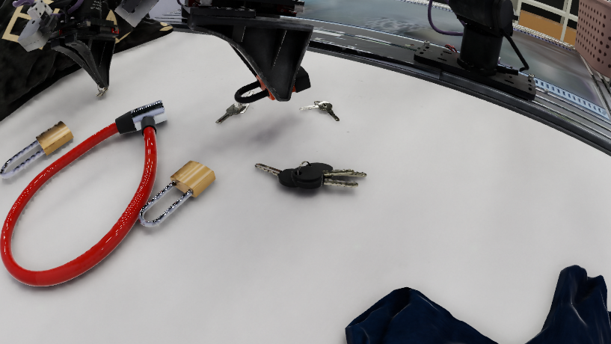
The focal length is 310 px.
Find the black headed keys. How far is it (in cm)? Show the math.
Location: (314, 171)
Opposite edges: (274, 174), (366, 174)
Apparent size = 366 - 274 = 92 px
Physical size: about 7.7 cm
Depth = focal length * physical size / apparent size = 310 * 7.7 / 92 = 25.9 cm
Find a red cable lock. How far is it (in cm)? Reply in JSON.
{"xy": [136, 120], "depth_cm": 33.4}
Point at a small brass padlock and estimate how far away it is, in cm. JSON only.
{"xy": [184, 177], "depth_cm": 25.6}
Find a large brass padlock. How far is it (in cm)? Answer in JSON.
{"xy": [56, 131], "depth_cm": 34.6}
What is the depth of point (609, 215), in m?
0.178
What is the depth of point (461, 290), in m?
0.168
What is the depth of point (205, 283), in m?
0.195
